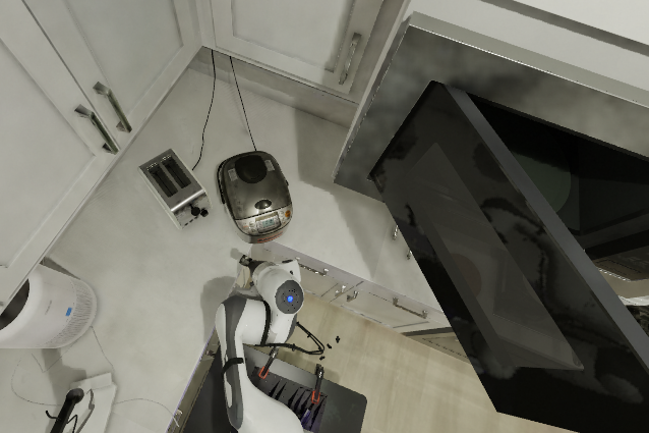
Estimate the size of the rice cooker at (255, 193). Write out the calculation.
Actual span: about 33.6 cm
Endpoints: (238, 154), (275, 238)
Span in pixels = sqrt((275 - 238)^2 + (238 - 154)^2) = 92 px
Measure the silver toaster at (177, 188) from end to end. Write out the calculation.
Actual span: about 27.4 cm
Endpoints: (154, 157), (198, 217)
Span in pixels = sqrt((198 - 154)^2 + (217 - 157)^2) = 74 px
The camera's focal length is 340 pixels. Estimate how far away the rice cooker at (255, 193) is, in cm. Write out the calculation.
Depth = focal length * actual span / span in pixels = 340 * 33.6 / 92 = 124.2 cm
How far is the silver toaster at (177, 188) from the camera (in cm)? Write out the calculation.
Depth = focal length * actual span / span in pixels = 340 * 27.4 / 74 = 125.9 cm
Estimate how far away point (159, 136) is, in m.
1.479
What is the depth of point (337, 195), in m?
1.434
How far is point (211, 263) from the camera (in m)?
1.259
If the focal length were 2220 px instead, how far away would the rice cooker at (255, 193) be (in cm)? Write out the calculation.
Depth = focal length * actual span / span in pixels = 2220 * 33.6 / 92 = 810.8 cm
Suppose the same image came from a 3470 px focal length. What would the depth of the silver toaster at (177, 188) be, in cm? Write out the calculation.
Depth = focal length * actual span / span in pixels = 3470 * 27.4 / 74 = 1284.8 cm
